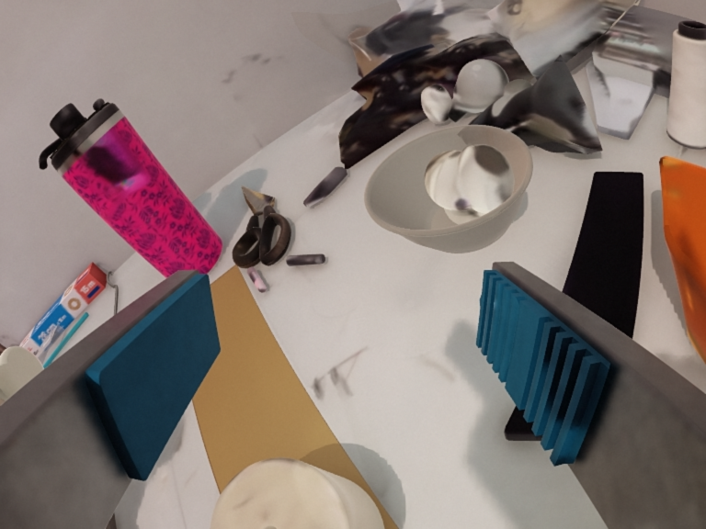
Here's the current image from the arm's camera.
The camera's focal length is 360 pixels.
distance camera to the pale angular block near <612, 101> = 303 mm
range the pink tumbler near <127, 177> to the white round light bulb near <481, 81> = 404 mm
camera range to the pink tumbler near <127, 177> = 327 mm
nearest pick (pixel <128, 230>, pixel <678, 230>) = pixel <678, 230>
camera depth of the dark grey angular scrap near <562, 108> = 252 mm
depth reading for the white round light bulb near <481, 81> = 361 mm
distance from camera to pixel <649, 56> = 286 mm
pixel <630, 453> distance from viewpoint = 33 mm
